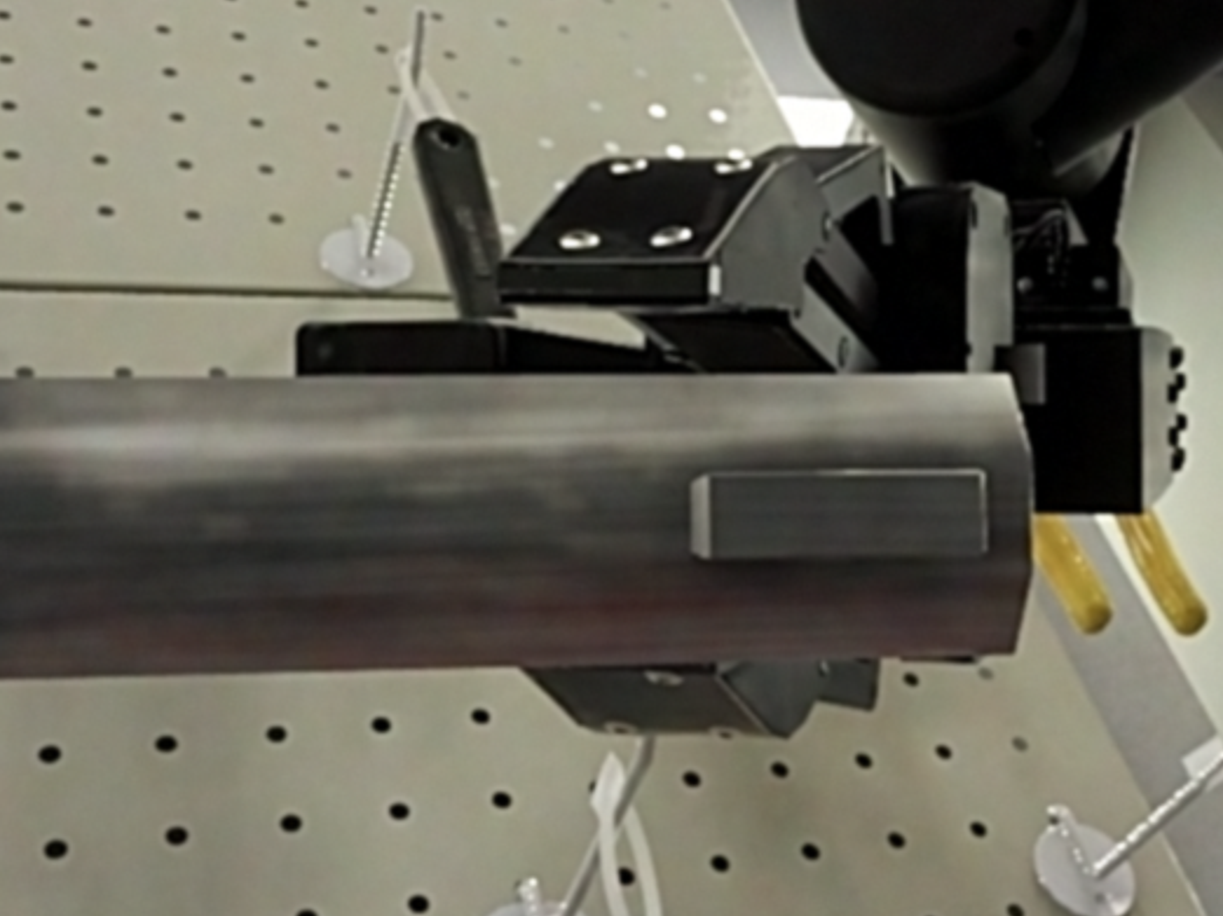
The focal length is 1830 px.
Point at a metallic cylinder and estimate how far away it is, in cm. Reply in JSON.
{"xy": [354, 551], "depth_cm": 14.2}
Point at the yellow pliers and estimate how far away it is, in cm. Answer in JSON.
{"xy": [1196, 614], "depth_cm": 54.1}
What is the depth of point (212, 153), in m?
0.68
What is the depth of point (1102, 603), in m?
0.52
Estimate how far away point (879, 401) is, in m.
0.15
